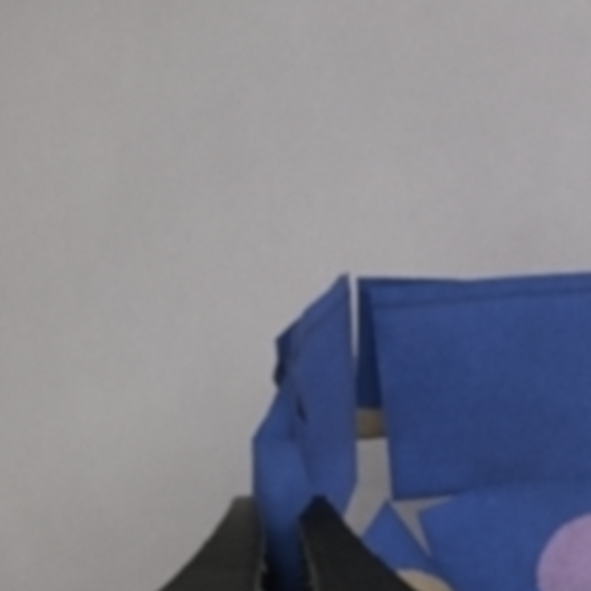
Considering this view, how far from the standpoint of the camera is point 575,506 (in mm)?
171

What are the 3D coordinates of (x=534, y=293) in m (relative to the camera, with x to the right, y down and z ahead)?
(0.076, -0.003, 0.154)

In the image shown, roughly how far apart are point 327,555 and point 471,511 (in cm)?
11.8

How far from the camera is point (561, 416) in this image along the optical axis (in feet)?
0.54

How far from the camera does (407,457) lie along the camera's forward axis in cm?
17.5

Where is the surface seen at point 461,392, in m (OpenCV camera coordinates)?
(0.056, 0.031, 0.166)

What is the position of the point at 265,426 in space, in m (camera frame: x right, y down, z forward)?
(-0.007, 0.030, 0.115)

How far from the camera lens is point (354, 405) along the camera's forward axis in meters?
0.17

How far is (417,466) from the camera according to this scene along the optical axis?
176mm

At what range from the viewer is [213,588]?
0.220 ft

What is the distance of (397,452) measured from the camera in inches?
6.92

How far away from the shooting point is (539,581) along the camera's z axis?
169mm

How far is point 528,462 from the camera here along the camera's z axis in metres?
0.17
